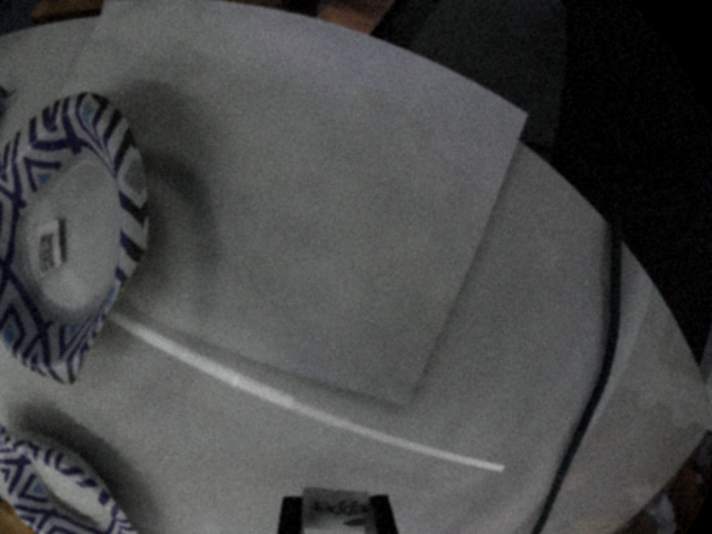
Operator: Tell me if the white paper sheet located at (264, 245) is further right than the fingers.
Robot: No
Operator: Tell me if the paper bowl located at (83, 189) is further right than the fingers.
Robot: No
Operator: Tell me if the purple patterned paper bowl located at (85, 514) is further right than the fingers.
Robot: No
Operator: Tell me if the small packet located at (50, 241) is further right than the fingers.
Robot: No
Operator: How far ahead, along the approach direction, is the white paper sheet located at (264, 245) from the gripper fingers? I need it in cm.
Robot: 6.0 centimetres along the approach axis.
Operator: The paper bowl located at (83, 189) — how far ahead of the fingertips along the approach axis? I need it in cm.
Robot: The paper bowl located at (83, 189): 5.6 centimetres.
